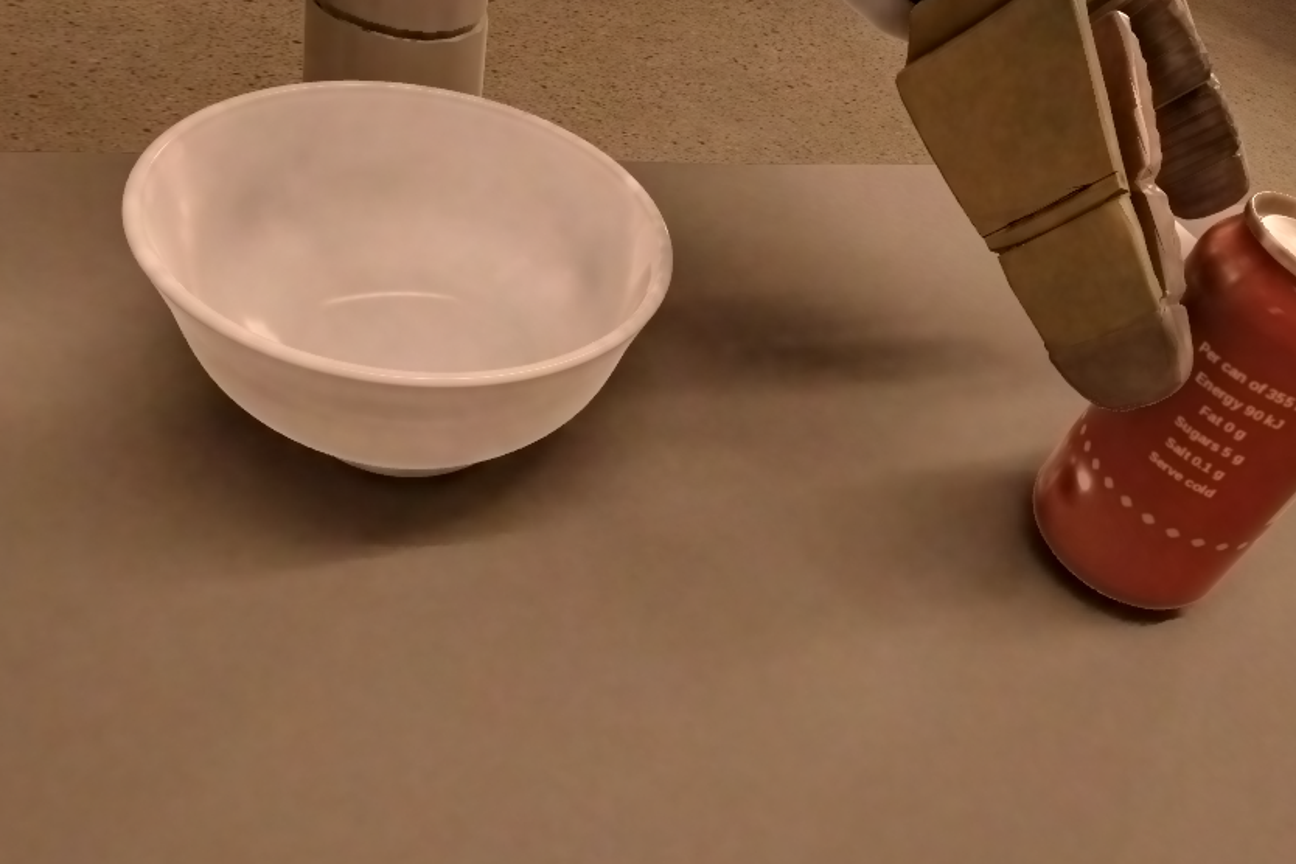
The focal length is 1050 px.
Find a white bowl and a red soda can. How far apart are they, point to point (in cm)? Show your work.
White bowl: at (437, 320), depth: about 32.1 cm
Red soda can: at (1281, 372), depth: about 26.1 cm
Offset across the image: about 23.1 cm
Depth offset = 32.1 - 26.1 = 6.0 cm
Straight-line distance = sqrt(offset across the image^2 + depth offset^2) = sqrt(23.1^2 + 6.0^2) = 23.9 cm
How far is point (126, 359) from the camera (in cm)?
29.3
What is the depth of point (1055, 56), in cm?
22.3
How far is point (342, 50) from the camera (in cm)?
90.1
